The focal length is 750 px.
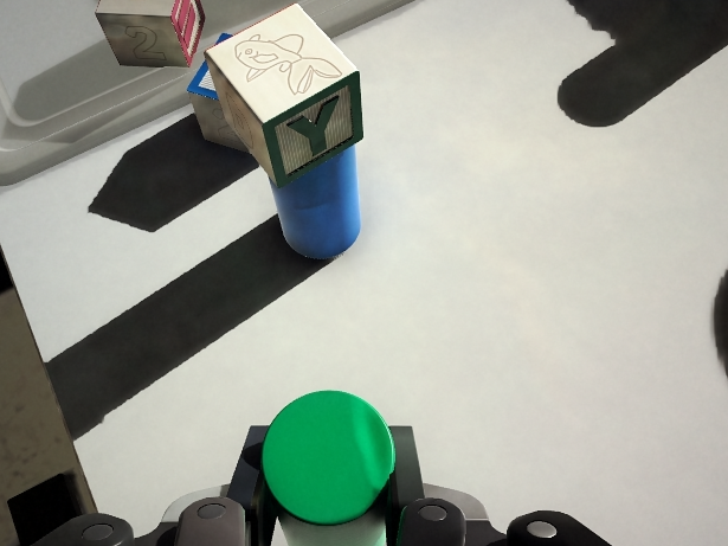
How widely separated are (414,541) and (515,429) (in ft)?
0.393

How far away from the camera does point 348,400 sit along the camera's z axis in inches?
6.46

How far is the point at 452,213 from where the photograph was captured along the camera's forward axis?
27.7 cm

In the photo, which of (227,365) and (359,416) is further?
(227,365)

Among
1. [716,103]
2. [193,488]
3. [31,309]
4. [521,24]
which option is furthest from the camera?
[521,24]

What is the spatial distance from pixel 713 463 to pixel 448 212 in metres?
0.121

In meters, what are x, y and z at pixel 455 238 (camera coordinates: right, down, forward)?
(0.033, -0.013, 0.273)

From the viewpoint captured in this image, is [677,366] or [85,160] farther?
[85,160]

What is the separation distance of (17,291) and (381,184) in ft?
0.457

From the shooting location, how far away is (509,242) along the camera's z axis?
0.271 metres

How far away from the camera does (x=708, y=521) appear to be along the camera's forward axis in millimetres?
226

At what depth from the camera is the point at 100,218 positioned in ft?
0.927

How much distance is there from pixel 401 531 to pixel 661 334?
15.6cm

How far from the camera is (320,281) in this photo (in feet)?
0.876

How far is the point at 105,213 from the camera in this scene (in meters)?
0.284

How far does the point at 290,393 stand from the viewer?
0.249 m

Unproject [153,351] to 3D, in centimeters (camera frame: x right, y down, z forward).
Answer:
(-7.3, 2.7, 25.8)
